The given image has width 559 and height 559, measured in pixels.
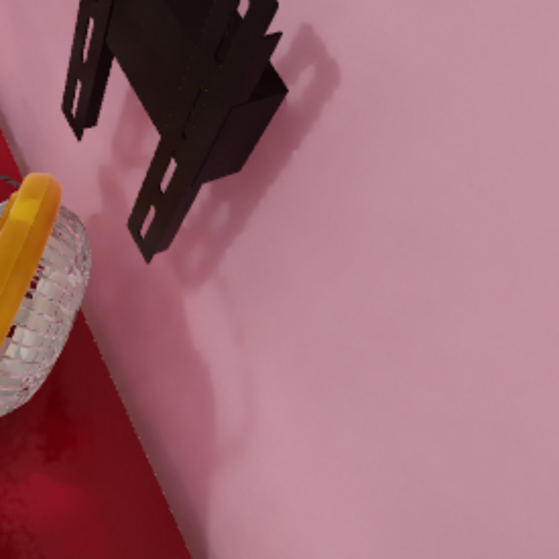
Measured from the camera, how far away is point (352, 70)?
339mm

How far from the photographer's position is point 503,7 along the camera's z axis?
0.269 metres

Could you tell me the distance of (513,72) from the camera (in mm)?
275

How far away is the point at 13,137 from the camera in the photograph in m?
0.867

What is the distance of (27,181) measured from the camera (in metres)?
0.563

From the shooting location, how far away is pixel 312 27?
0.350 meters

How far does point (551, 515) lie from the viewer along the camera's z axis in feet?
1.106

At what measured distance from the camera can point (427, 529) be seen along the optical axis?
413mm
